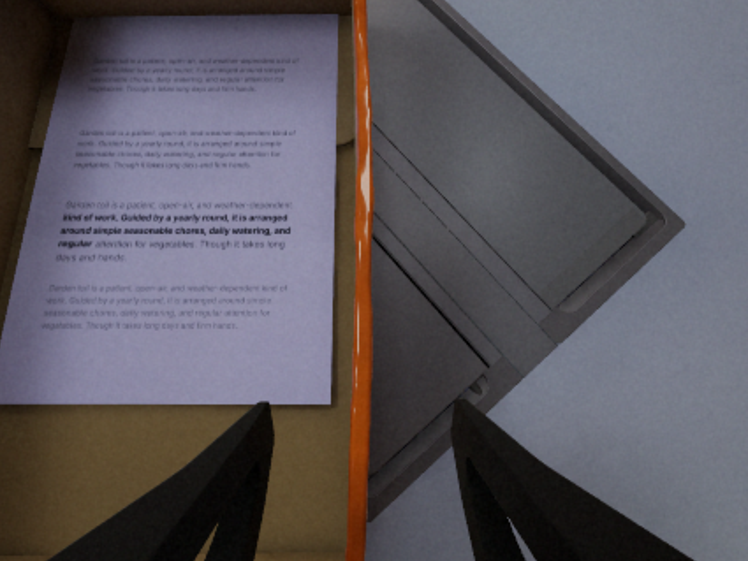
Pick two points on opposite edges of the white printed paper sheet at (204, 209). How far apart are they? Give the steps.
Physical size: about 21.0 cm
Endpoints: (30, 206), (334, 212)
Size in pixels = sqrt((334 - 30)^2 + (212 - 206)^2) = 304 px
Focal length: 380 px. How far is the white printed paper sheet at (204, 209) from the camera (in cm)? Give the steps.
Depth = focal length * physical size / size in pixels = 380 * 21.0 / 304 = 26.2 cm
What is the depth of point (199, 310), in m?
0.243
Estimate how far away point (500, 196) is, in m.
0.281
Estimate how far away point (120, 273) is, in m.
0.249
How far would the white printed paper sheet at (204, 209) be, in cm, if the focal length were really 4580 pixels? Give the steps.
Depth = focal length * physical size / size in pixels = 4580 * 21.0 / 304 = 316.4 cm
